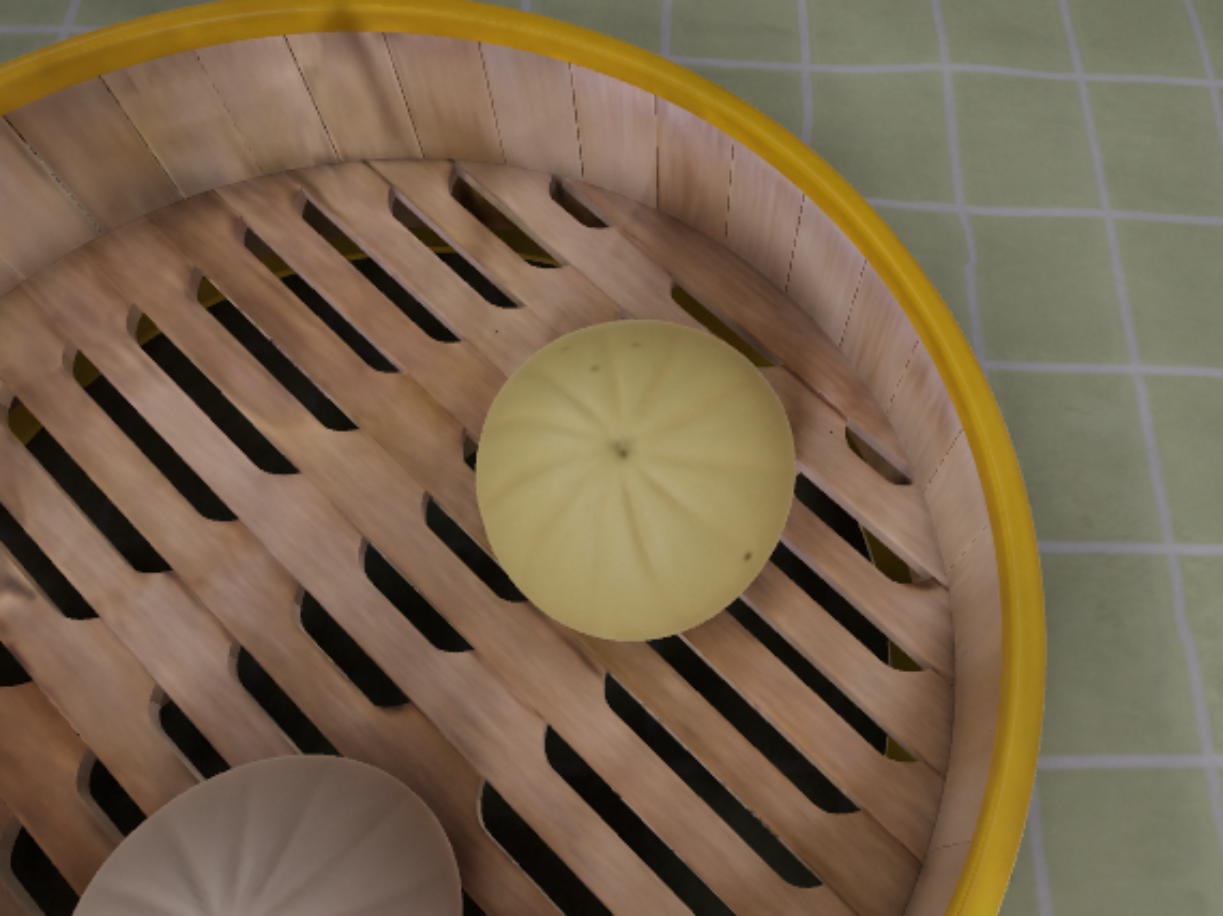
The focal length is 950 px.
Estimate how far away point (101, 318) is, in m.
0.189
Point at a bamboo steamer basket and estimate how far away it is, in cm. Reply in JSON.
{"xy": [370, 134], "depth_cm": 20.2}
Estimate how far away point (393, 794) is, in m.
0.139
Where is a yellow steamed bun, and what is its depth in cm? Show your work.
Pixel: (619, 470)
Edges: (636, 320), (636, 641)
Size in the image = 641 - 320 = 321 px
Physical size ≈ 5.3 cm
Distance from the camera = focal length * physical size / size in the image = 950 * 5.3 / 321 = 15.7 cm
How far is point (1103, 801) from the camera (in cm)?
19.5
